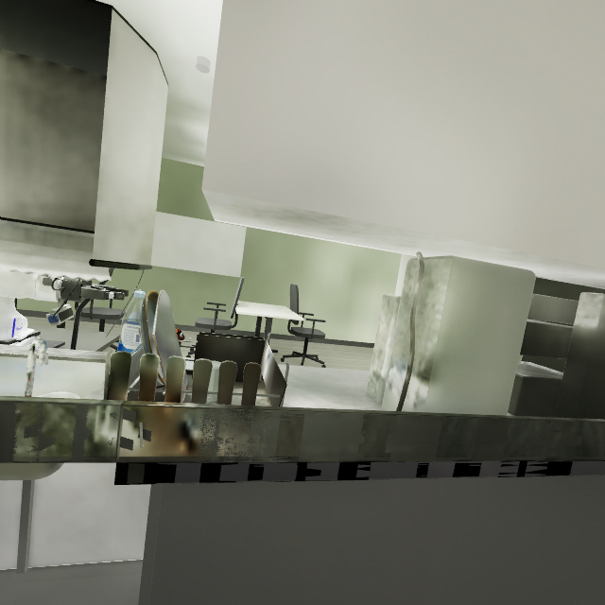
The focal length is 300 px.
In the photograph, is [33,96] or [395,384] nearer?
[33,96]

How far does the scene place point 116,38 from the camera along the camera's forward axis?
443 mm

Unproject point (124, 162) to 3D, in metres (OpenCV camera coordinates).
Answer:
(-0.287, -0.226, 0.487)

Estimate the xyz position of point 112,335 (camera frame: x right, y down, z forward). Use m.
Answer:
(-1.065, 0.182, 1.689)

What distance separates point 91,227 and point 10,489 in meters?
1.01

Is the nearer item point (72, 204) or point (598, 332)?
point (72, 204)

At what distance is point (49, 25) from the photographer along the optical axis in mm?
481

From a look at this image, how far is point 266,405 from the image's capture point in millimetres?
791

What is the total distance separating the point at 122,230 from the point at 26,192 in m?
0.27

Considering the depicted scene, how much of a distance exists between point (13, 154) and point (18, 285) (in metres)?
0.40

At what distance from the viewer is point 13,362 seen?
2.989 ft

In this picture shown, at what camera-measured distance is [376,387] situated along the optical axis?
93.4 centimetres

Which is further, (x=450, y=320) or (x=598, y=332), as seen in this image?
(x=598, y=332)

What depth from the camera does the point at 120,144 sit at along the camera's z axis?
18.74 inches

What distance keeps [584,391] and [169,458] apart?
3.855ft

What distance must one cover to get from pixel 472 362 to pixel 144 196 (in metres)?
0.77

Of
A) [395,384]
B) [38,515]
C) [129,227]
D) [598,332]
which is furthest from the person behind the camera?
[38,515]

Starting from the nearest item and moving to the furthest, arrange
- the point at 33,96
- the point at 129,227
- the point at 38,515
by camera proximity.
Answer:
the point at 129,227
the point at 33,96
the point at 38,515

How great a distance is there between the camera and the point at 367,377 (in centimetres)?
117.3

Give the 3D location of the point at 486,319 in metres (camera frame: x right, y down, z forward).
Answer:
(0.426, 0.041, 0.700)

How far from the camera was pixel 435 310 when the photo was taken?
0.68 m

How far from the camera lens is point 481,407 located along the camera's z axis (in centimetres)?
72.7

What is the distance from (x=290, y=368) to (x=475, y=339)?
2.160 ft
